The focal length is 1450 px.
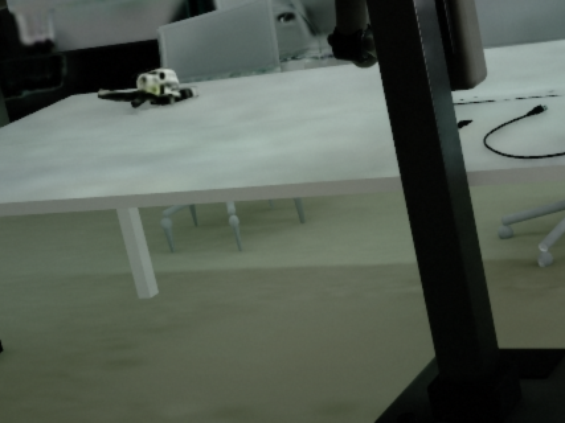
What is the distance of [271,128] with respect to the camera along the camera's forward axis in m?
3.76

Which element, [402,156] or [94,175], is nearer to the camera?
[402,156]

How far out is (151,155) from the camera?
3759 millimetres

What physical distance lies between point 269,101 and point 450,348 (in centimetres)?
136.1

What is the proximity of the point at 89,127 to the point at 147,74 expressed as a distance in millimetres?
265

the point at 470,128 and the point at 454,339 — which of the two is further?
the point at 470,128

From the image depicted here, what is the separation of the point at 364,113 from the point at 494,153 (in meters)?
0.71

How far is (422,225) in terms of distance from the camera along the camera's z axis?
9.528 feet

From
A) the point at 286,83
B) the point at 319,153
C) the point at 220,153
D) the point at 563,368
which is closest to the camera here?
the point at 563,368

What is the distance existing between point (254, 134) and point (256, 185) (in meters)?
0.54

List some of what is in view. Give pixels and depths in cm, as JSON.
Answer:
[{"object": "black cable", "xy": [535, 111], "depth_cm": 329.8}]

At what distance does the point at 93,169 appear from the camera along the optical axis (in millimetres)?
3735

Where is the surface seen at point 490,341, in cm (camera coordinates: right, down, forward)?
(42.8, 26.9, 299.0)

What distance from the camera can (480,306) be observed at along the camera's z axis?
2957 mm

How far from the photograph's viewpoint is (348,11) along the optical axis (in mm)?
3094

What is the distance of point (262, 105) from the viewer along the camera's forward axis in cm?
409.7

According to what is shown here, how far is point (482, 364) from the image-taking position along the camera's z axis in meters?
2.95

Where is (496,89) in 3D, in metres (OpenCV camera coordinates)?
(0.540, -0.308, 3.650)
